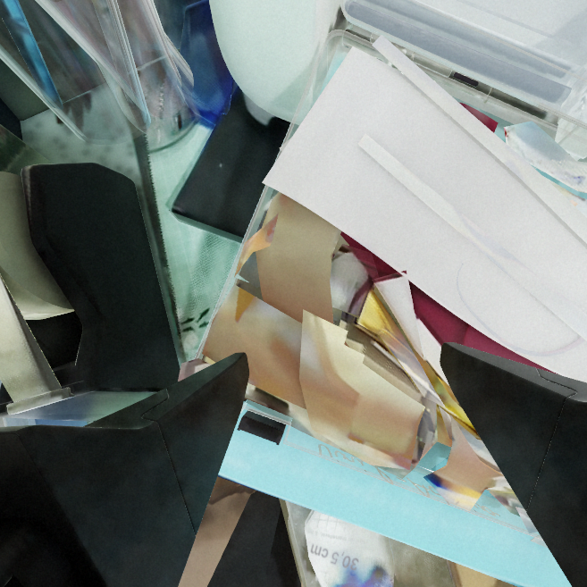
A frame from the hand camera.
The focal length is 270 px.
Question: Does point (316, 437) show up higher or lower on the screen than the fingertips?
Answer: lower

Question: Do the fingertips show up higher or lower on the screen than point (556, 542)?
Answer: higher

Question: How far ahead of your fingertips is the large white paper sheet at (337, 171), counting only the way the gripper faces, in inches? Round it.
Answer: 4 inches

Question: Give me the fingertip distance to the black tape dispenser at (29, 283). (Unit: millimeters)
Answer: 187 millimeters

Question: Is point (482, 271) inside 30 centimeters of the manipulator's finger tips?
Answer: yes

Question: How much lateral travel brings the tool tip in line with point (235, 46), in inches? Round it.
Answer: 3 inches to the left

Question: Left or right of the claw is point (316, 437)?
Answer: left

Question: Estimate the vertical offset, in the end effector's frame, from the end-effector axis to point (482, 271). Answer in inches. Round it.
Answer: 1 inch up

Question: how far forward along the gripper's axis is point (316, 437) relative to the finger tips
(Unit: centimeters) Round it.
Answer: 4 centimeters

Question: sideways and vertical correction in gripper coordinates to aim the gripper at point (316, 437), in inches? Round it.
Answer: 1 inch to the left, then 3 inches down

